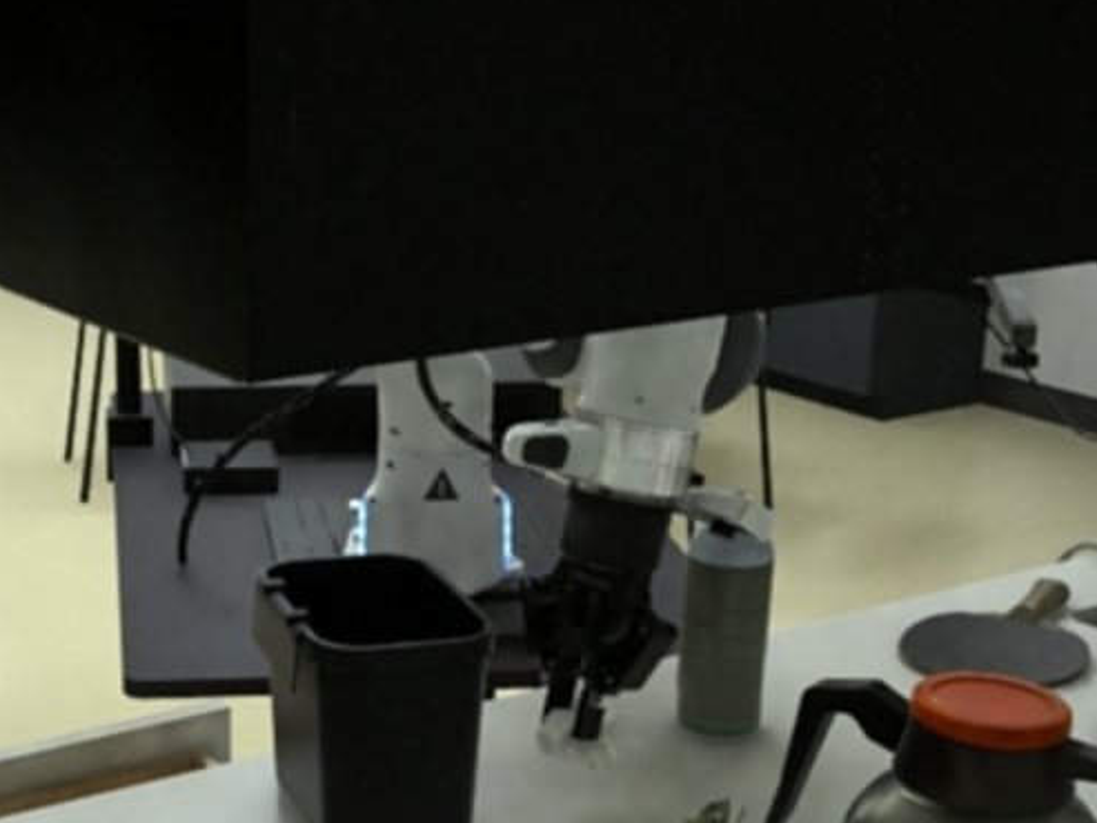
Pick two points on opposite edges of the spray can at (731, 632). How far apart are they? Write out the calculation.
Physical size ≈ 6.4 cm
Edge pixels: (681, 628), (767, 635)
Size in pixels = √((767 − 681)² + (635 − 628)²) = 86 px
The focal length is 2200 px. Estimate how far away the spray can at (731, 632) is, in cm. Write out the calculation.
Distance = focal length × physical size / size in pixels = 2200 × 6.4 / 86 = 163.7 cm
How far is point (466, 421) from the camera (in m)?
2.120
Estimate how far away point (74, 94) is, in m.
0.879
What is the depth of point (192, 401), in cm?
268.5
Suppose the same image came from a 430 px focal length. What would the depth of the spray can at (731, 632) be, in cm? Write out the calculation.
Distance = focal length × physical size / size in pixels = 430 × 6.4 / 86 = 32.0 cm
